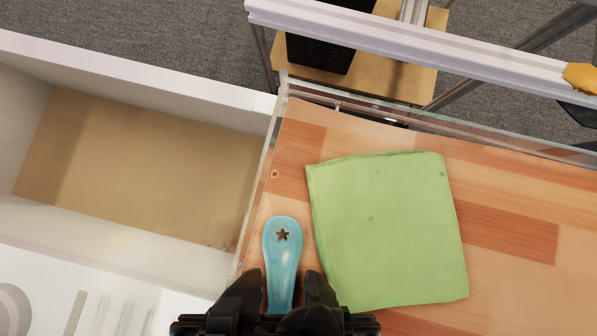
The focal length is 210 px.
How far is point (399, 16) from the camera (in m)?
0.212
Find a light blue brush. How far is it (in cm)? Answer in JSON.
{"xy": [280, 282], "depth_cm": 14.0}
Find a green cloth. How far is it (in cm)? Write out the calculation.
Location: (382, 236)
Edges: (372, 152), (399, 306)
Span in pixels = √((399 - 372)² + (306 - 152)²) = 156 px
Real span ≈ 10.8 cm
Depth = focal length × real span / span in pixels = 210 × 10.8 / 156 = 14.5 cm
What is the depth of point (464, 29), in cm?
73.7
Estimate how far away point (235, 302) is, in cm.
10.2
